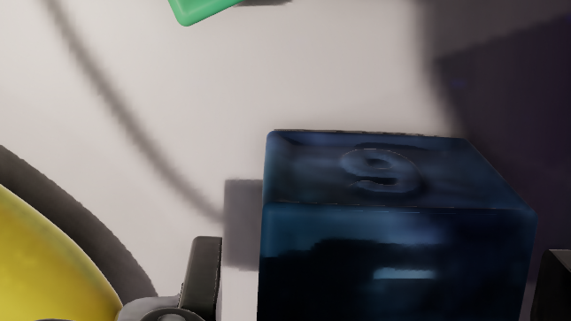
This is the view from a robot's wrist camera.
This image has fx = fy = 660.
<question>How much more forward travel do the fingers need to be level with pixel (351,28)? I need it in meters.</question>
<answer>About 0.028 meters, forward only.</answer>
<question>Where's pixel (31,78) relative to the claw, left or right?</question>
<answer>From what I can see, left.</answer>
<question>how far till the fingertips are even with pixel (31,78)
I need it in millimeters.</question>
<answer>30 millimeters from the fingertips.</answer>
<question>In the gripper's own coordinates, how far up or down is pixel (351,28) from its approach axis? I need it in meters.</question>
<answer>Move the gripper 0.055 meters up.</answer>
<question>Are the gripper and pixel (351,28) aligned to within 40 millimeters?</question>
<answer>no</answer>
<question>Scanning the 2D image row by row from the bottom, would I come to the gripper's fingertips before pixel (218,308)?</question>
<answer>No.</answer>
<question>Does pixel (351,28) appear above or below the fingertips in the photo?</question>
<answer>Pixel (351,28) appears above the fingertips in the photo.</answer>
